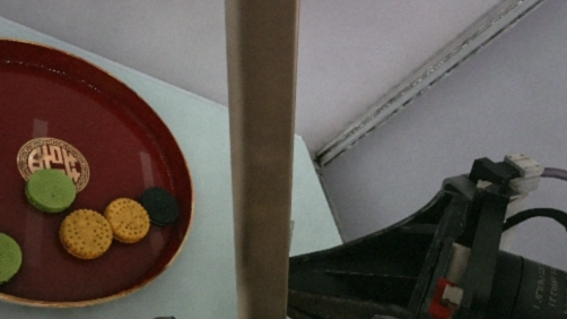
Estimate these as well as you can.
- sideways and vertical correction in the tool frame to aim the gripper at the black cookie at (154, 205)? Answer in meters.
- 0.113 m to the left, then 0.200 m down
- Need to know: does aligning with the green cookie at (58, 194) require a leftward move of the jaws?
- Yes
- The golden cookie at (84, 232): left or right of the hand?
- Left
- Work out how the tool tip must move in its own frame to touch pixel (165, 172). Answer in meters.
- 0.113 m to the left, then 0.200 m down, then 0.379 m forward
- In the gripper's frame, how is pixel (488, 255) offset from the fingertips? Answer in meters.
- 0.099 m to the right, then 0.049 m down, then 0.072 m forward
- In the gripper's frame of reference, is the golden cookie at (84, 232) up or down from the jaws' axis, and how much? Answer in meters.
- 0.176 m down
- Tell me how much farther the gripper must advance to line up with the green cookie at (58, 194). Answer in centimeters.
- Roughly 26.4 cm
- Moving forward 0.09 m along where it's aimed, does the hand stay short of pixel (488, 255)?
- No
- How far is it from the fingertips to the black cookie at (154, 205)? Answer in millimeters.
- Roughly 388 mm
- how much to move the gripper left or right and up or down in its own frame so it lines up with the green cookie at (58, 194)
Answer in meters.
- 0.189 m to the left, then 0.151 m down
